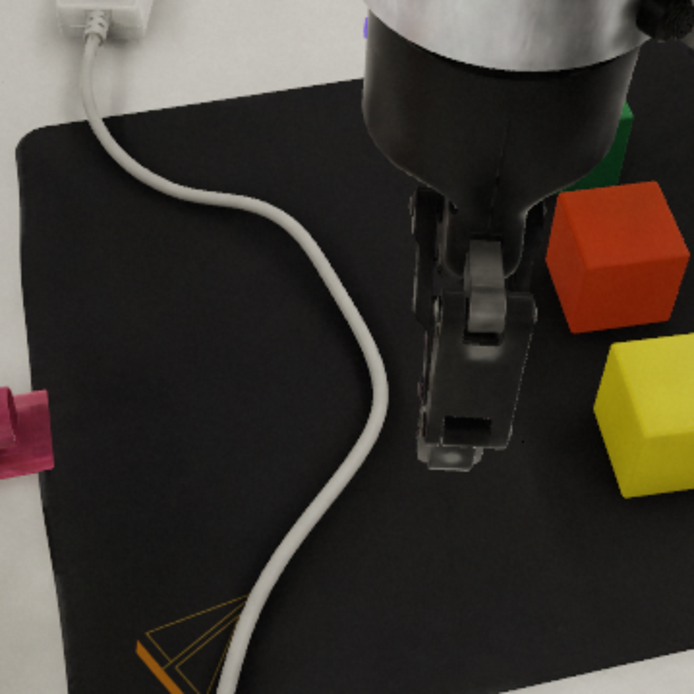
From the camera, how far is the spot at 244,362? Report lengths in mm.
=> 601
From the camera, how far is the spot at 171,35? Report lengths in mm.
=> 752
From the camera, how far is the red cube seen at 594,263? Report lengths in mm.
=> 572
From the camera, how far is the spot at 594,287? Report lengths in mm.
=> 582
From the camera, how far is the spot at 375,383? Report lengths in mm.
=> 583
